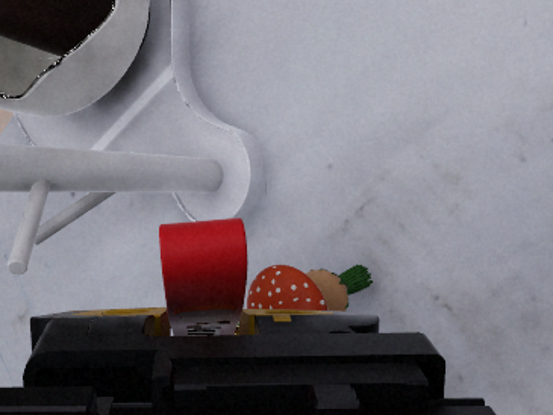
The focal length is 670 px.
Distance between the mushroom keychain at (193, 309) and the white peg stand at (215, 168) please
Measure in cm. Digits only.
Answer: 22.8
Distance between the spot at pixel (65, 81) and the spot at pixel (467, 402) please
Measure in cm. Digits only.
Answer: 29.0
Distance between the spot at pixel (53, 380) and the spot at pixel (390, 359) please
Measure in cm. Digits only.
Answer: 5.7
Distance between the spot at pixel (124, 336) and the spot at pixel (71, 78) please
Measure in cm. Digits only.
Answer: 26.1
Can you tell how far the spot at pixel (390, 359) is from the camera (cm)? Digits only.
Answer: 11.5
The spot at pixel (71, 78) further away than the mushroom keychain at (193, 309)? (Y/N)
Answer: Y
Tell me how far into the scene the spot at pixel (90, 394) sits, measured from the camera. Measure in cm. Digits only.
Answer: 10.1
